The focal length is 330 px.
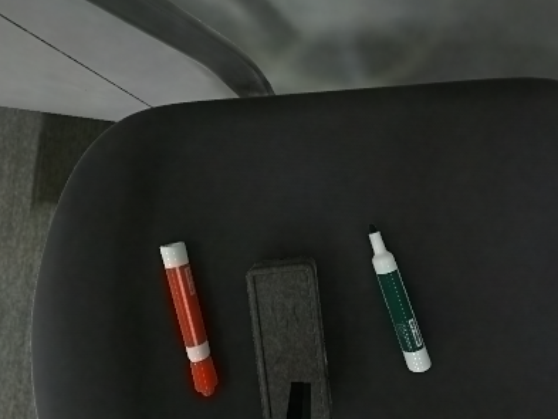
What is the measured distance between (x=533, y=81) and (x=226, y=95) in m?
0.50

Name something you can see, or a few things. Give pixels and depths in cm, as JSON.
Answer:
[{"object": "red marker", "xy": [178, 289], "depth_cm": 26.1}]

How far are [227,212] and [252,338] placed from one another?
10.5 cm

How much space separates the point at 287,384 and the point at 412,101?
23.0 centimetres

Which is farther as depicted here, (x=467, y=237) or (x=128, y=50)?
(x=128, y=50)

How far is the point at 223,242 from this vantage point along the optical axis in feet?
0.89

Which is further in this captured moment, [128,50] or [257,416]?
[128,50]

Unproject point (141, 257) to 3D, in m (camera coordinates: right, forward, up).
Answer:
(-0.110, 0.285, -0.041)

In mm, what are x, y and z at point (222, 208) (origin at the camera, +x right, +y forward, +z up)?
(-42, 270, 0)

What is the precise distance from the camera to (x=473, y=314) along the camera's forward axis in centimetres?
24.7

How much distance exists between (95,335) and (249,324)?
0.13 meters

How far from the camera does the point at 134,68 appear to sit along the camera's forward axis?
22.55 inches

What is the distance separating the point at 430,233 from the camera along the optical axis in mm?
249

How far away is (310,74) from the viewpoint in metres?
0.47

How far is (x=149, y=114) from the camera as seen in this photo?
283mm

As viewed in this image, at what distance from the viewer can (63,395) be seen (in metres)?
0.30

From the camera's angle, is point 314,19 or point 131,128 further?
point 314,19

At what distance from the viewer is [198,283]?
27.7 cm
